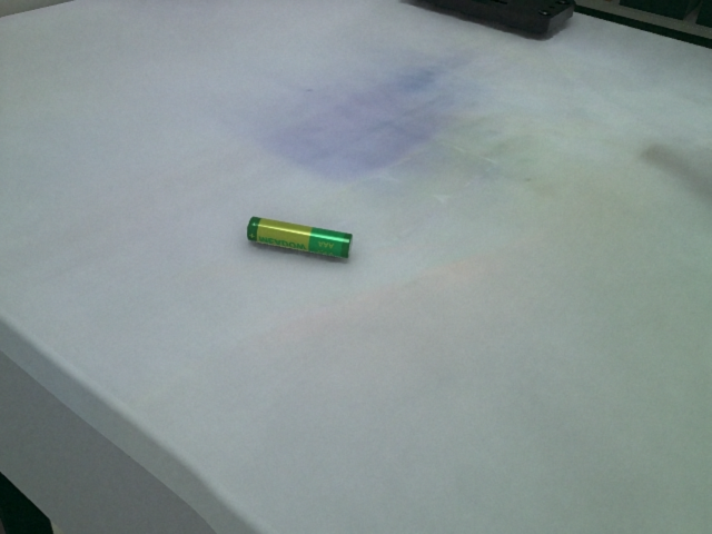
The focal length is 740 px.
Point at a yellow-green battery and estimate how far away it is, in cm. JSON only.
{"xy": [257, 230], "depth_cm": 30.2}
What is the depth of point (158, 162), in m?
0.354
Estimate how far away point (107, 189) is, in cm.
33.1
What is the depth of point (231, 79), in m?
0.440
